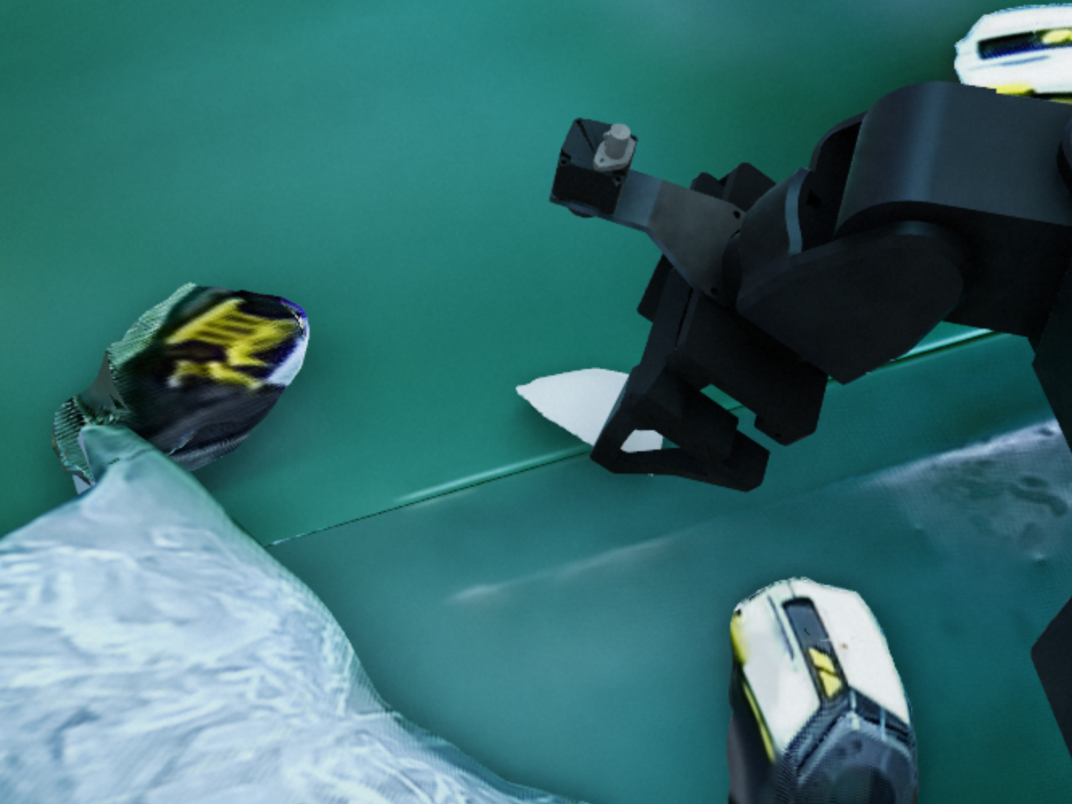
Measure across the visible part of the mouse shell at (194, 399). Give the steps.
Real span ~ 7.5 cm
Opposite edges: (124, 338), (242, 442)
Apparent span = sqrt((242 - 124)**2 + (442 - 338)**2) = 157 px
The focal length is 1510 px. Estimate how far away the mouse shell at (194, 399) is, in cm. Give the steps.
Depth = focal length * real span / apparent span = 1510 * 7.5 / 157 = 72.1 cm
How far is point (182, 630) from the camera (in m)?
0.615
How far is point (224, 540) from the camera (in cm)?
64.4
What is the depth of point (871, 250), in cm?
50.1
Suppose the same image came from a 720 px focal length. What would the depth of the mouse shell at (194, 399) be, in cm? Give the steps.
Depth = focal length * real span / apparent span = 720 * 7.5 / 157 = 34.4 cm
